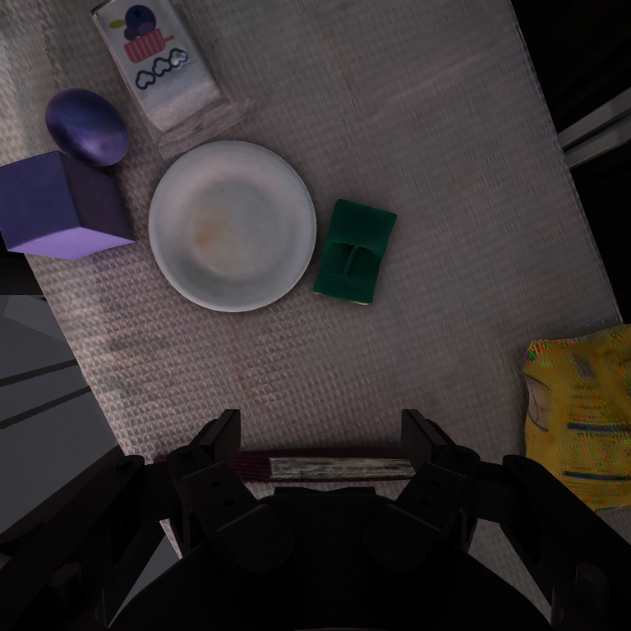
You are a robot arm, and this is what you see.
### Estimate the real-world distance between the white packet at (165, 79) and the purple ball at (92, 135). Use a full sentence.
The distance from the white packet at (165, 79) to the purple ball at (92, 135) is 3.4 inches.

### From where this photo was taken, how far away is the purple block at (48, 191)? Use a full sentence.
Relative to the camera, the purple block at (48, 191) sits at a depth of 9.1 inches.

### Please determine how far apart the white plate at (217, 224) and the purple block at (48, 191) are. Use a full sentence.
The purple block at (48, 191) lies at a distance from the white plate at (217, 224) of about 5.3 inches.

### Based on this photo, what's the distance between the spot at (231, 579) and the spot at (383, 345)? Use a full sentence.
The distance separating the spot at (231, 579) and the spot at (383, 345) is roughly 10.8 inches.

